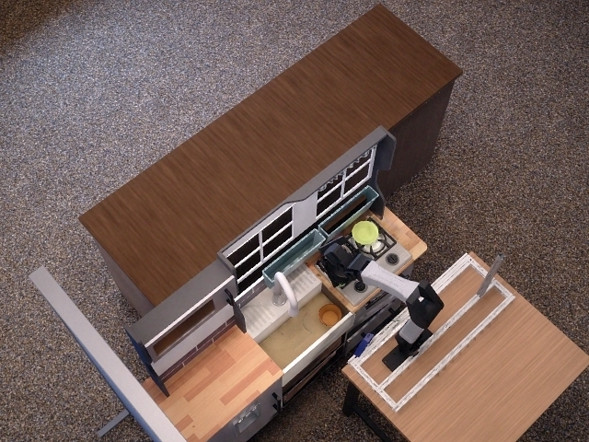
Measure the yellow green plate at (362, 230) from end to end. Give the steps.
True span ≈ 9.3 cm
Edge pixels: (352, 232), (378, 232)
Span in the image = 378 - 352 = 26 px
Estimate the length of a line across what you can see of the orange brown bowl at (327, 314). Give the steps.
True span ≈ 8.4 cm
Edge pixels: (321, 323), (338, 306)
Span in the image = √((338 - 321)² + (323 - 306)²) = 24 px
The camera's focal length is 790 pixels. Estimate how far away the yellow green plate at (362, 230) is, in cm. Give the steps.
Depth = focal length × true span / span in the image = 790 × 9.3 / 26 = 282.6 cm
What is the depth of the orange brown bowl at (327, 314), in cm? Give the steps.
Depth = focal length × true span / span in the image = 790 × 8.4 / 24 = 276.5 cm
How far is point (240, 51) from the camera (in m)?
3.98
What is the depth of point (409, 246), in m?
2.90
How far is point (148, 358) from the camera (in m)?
2.31
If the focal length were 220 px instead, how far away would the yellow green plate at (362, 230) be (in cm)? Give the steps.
Depth = focal length × true span / span in the image = 220 × 9.3 / 26 = 78.7 cm
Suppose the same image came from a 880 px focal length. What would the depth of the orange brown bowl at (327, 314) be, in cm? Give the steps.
Depth = focal length × true span / span in the image = 880 × 8.4 / 24 = 308.0 cm
